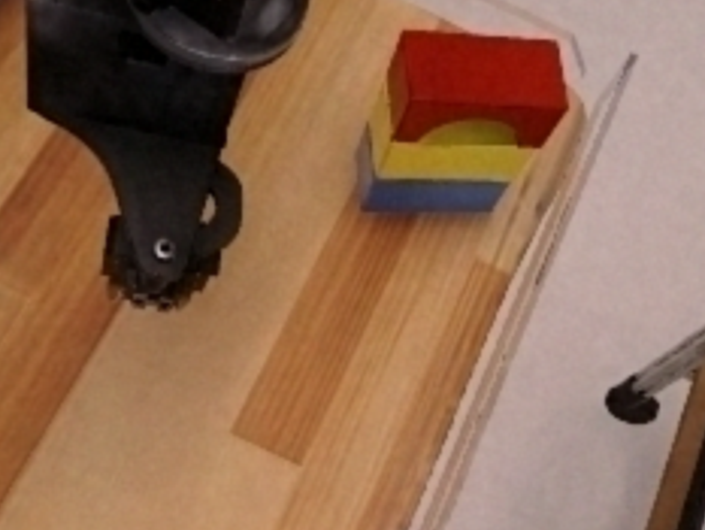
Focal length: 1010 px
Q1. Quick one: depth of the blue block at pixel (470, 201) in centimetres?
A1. 43.5

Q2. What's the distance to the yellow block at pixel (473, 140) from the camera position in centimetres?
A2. 39.2

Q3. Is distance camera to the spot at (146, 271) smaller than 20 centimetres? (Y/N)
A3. N.

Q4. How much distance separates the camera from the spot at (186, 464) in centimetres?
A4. 38.0

